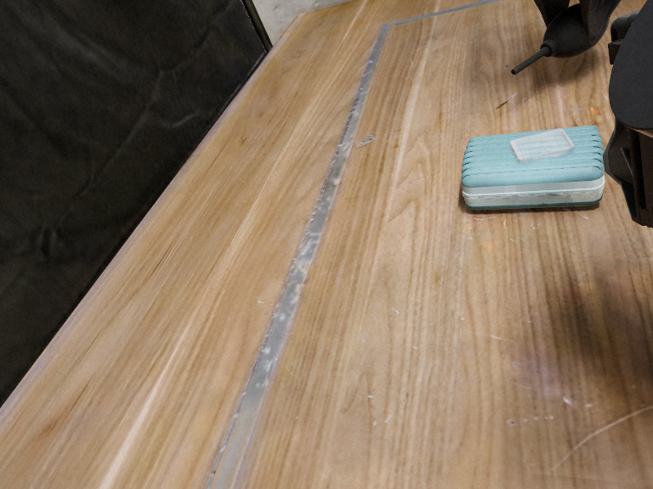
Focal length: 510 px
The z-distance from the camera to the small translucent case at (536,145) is 18.3 inches.
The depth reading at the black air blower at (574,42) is 22.5 inches.
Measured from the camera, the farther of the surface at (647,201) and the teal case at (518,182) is the teal case at (518,182).
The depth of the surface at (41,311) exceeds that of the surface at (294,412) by 6.2 inches.
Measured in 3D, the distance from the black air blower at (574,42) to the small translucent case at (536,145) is 7.4 inches.
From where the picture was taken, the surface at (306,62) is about 37.7 inches away.
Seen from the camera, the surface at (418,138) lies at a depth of 25.0 inches.
